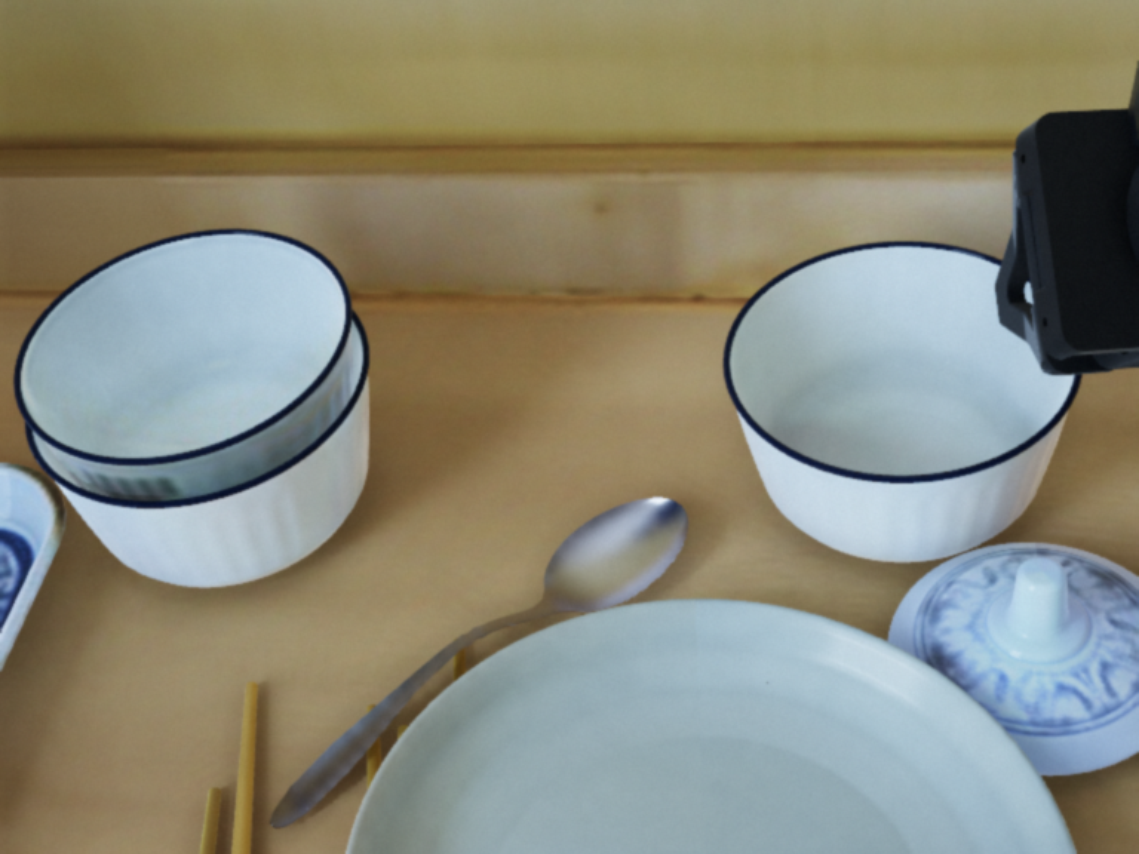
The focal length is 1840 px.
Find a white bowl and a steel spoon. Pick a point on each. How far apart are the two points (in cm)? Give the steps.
White bowl: at (860, 461), depth ≈ 62.5 cm
Steel spoon: at (622, 553), depth ≈ 61.2 cm
Difference in the image plane ≈ 8.7 cm
Depth difference = 62.5 - 61.2 = 1.3 cm
Distance = √(difference in the image plane² + depth difference²) = √(8.7² + 1.3²) = 8.8 cm
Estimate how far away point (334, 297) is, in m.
0.623
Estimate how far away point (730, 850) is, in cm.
51.7
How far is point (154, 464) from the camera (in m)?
0.564
